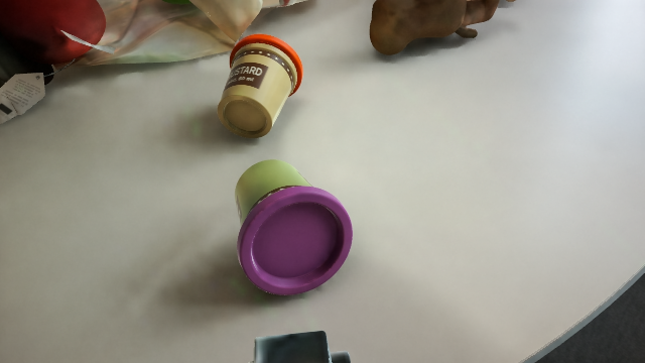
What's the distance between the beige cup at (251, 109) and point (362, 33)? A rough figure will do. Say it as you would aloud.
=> seventeen centimetres
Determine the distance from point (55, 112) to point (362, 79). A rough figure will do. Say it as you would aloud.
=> twenty-four centimetres
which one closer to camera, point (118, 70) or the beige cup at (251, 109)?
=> the beige cup at (251, 109)
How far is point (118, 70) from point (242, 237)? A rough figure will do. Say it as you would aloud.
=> thirty-one centimetres
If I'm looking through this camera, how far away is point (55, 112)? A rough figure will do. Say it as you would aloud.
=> forty-two centimetres
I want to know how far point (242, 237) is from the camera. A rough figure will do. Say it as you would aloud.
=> twenty-three centimetres
